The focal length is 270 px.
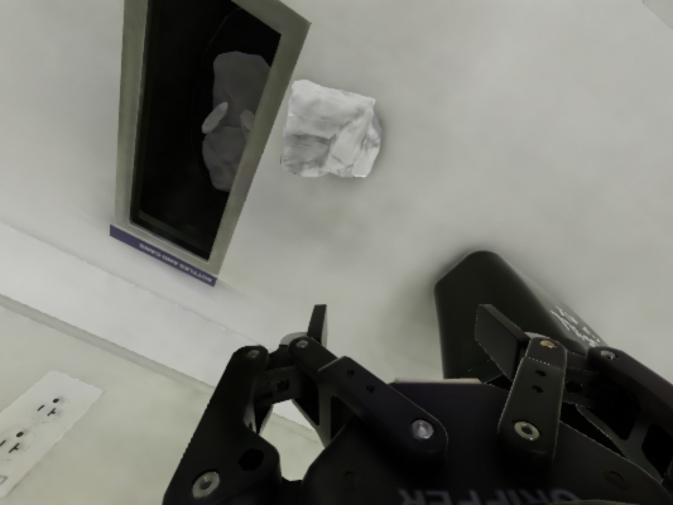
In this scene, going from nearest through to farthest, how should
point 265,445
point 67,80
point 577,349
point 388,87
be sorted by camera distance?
point 265,445 → point 577,349 → point 388,87 → point 67,80

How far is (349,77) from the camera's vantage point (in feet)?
0.849

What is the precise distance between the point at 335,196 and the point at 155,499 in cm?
42.8

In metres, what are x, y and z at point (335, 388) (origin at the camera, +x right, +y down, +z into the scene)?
(0.000, 0.042, 0.084)

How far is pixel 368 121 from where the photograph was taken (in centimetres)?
22.0

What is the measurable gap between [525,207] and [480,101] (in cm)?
12.7

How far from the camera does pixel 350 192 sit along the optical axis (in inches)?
12.58

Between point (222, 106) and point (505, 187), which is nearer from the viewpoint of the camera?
point (505, 187)

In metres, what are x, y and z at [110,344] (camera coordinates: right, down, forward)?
(-0.329, 0.133, 0.405)

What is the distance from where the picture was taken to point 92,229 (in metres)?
0.426

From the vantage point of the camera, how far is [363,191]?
0.316 m

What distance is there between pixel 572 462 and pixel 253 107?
561mm

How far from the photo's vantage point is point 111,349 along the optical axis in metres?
0.412

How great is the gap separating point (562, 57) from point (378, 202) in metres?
0.203

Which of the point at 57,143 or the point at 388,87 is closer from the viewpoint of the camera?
the point at 388,87

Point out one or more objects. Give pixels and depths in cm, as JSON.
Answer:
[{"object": "crumpled white paper", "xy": [335, 116], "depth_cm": 21.3}]

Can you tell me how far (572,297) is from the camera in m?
0.339

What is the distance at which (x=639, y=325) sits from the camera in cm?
34.3
